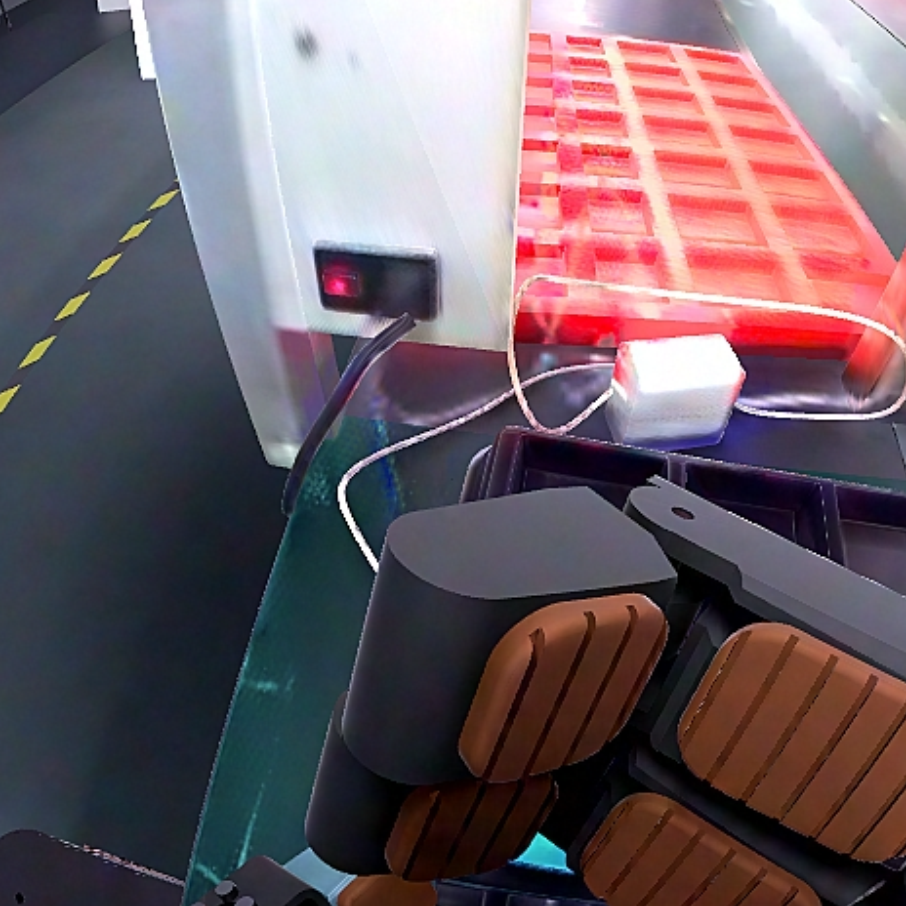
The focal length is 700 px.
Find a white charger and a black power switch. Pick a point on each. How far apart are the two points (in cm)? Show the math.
White charger: at (682, 385), depth ≈ 31.5 cm
Black power switch: at (352, 264), depth ≈ 25.6 cm
Difference in the image plane ≈ 14.2 cm
Depth difference = 31.5 − 25.6 = 5.9 cm
Total distance = √(difference in the image plane² + depth difference²) = √(14.2² + 5.9²) = 15.4 cm
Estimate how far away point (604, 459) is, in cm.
28.9
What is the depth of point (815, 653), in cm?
5.1
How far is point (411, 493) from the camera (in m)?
0.318
